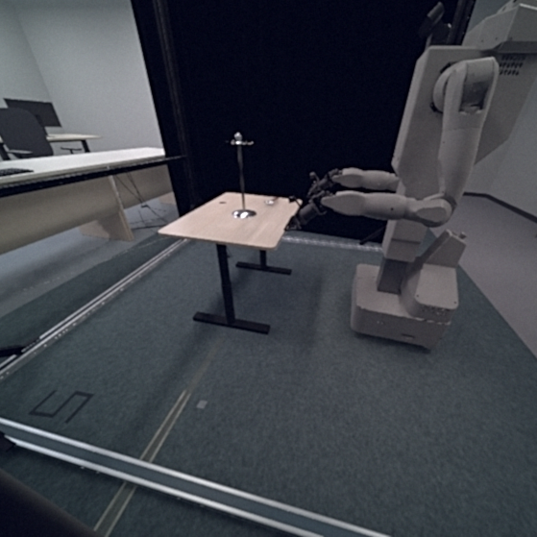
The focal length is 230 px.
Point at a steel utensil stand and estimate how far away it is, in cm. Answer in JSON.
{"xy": [251, 213], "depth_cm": 136.8}
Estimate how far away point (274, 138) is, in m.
2.244
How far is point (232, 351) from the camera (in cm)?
127.9
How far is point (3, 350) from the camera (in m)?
1.053
